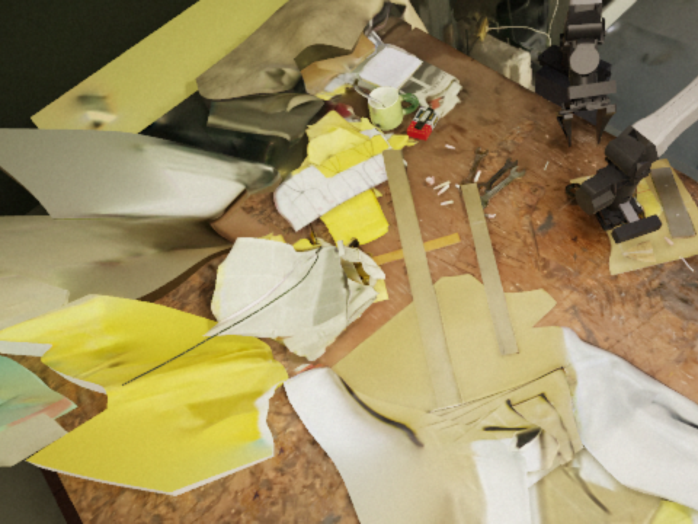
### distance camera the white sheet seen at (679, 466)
1.22 meters

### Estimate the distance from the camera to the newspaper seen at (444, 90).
1.87 meters

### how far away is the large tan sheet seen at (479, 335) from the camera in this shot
1.46 meters

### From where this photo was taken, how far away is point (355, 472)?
1.35 meters

